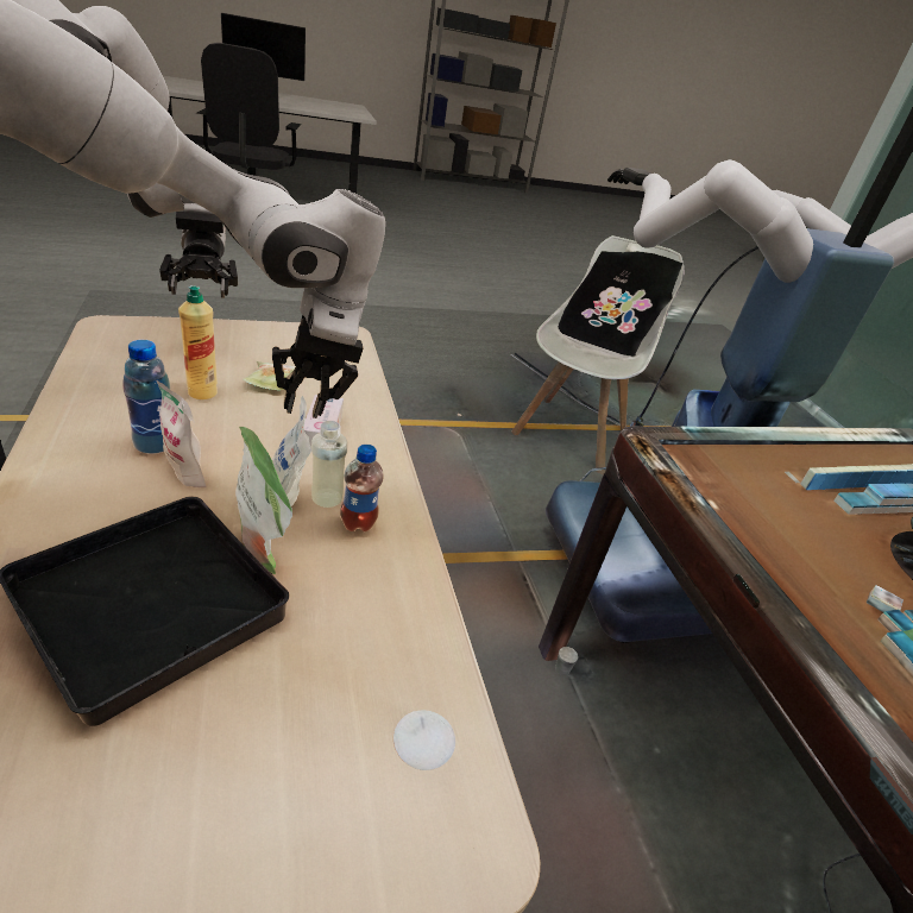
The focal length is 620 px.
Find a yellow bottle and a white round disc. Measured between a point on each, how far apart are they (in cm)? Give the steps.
Yellow bottle: pixel (194, 337), depth ≈ 119.0 cm
White round disc: pixel (430, 732), depth ≈ 76.4 cm
Difference across the image ≈ 74.3 cm
Depth difference = 119.0 - 76.4 = 42.6 cm
Distance = √(difference across the image² + depth difference²) = √(74.3² + 42.6²) = 85.6 cm
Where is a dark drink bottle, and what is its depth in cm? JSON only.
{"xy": [364, 490], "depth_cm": 97.0}
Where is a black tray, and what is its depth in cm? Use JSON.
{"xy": [114, 628], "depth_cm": 80.9}
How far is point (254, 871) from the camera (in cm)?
61.7
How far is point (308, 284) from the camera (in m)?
0.805
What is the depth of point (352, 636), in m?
0.863
